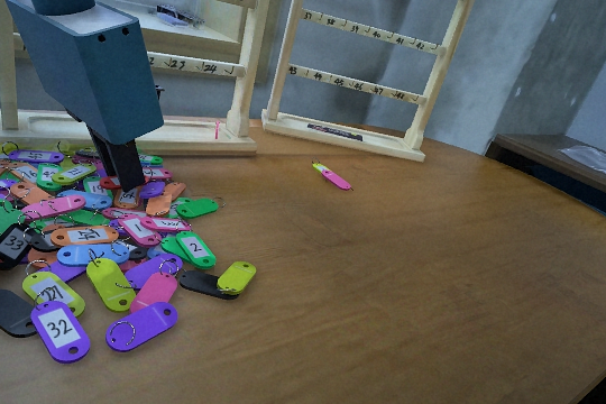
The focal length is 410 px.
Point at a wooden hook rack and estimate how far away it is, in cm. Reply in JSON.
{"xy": [277, 121], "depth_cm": 71.9}
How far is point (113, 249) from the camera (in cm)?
32.1
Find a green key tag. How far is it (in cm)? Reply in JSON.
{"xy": [171, 244], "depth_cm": 35.2}
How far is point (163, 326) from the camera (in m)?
0.28
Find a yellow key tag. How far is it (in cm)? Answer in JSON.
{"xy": [240, 269], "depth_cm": 34.7}
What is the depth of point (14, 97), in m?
0.43
